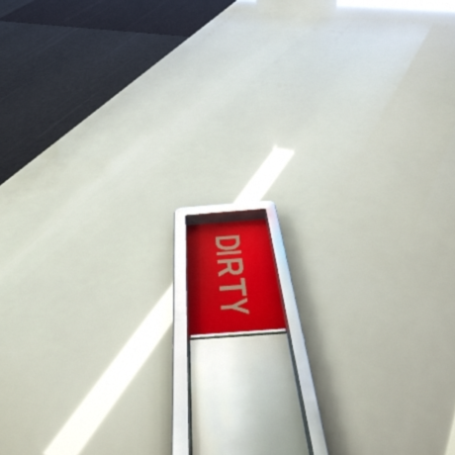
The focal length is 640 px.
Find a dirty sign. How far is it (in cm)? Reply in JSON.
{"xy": [246, 424], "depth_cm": 21.9}
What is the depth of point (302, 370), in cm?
23.1
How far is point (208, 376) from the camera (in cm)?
23.8
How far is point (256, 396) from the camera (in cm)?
22.8
